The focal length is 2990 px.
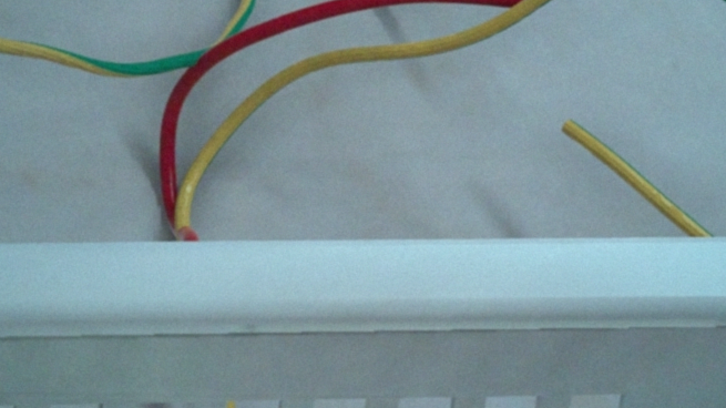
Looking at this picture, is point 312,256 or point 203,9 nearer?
point 312,256

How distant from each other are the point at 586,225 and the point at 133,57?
0.330 ft

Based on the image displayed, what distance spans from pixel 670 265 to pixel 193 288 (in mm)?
58

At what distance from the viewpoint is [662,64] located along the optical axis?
0.62 meters

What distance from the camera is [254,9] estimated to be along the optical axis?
0.63 m

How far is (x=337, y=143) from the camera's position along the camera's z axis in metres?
0.61

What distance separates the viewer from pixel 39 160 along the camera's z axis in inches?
23.96

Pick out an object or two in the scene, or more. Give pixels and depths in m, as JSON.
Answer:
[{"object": "red cable", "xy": [243, 39], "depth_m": 0.588}]

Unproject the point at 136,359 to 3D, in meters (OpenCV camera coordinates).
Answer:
(-0.026, 0.018, 0.350)

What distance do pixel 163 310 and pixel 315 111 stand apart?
0.27 metres

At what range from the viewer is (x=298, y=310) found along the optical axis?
0.35 meters

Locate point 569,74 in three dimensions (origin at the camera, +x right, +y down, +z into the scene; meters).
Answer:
(0.043, -0.027, 0.623)

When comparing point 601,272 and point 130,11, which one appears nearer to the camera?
point 601,272

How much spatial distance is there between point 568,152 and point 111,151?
9.3 centimetres

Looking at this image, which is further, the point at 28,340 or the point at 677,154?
the point at 677,154

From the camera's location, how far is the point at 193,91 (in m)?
0.62

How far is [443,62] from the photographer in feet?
2.04

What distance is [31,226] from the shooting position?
60.1cm
